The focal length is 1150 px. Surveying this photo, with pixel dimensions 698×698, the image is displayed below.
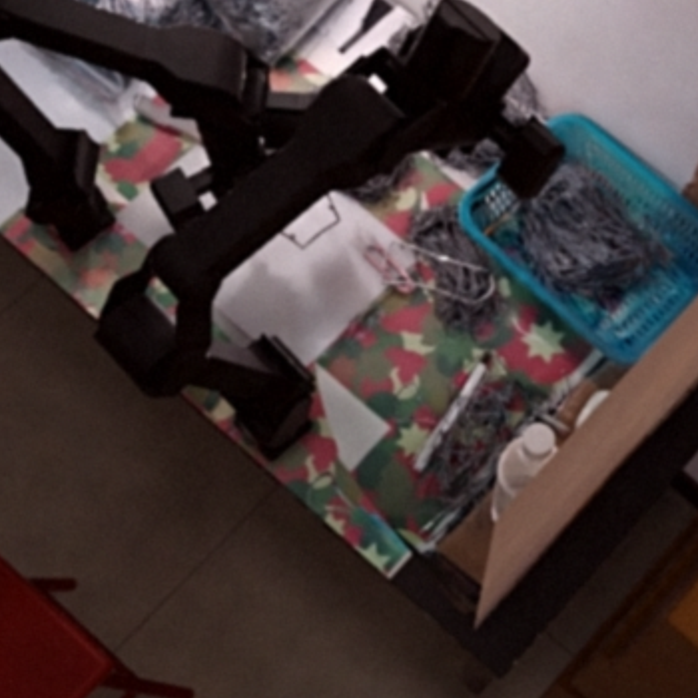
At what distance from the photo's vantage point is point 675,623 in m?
0.91

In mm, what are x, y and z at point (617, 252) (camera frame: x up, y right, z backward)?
(114, 315, -1339)

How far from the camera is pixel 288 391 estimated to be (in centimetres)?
118.3

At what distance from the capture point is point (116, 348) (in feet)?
3.16

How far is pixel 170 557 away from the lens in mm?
2033

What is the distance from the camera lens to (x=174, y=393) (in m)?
0.98

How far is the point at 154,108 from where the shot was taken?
1.49 meters

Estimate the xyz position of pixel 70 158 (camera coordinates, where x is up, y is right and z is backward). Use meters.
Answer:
(0.196, -0.287, -1.291)

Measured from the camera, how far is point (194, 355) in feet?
3.13

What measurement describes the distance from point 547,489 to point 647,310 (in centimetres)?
53.1

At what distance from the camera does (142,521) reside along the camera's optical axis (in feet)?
6.76

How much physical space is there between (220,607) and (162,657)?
0.409 feet
